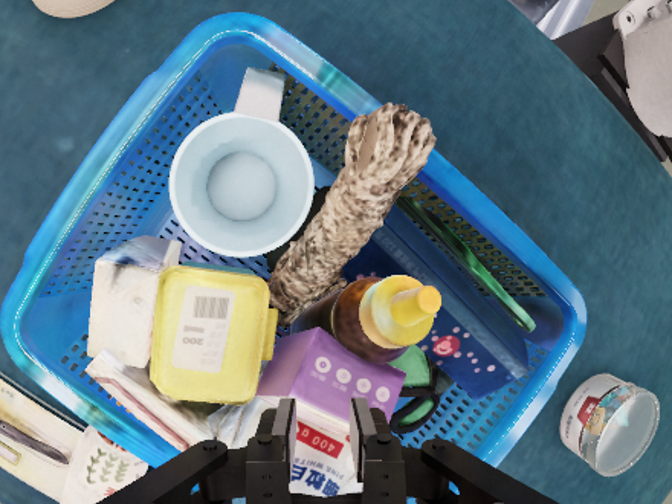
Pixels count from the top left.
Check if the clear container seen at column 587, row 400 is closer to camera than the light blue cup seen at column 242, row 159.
no
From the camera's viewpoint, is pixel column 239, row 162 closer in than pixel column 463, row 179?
no
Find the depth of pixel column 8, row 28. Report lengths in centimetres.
approximately 29.3 cm
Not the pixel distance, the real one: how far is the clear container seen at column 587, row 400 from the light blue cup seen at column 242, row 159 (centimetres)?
approximately 41.4 cm
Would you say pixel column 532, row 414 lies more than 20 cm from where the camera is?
yes
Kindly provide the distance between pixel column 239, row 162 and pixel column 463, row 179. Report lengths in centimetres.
approximately 16.9 cm
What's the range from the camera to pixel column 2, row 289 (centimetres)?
approximately 32.2 cm
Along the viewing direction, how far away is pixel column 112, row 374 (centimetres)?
approximately 25.5 cm
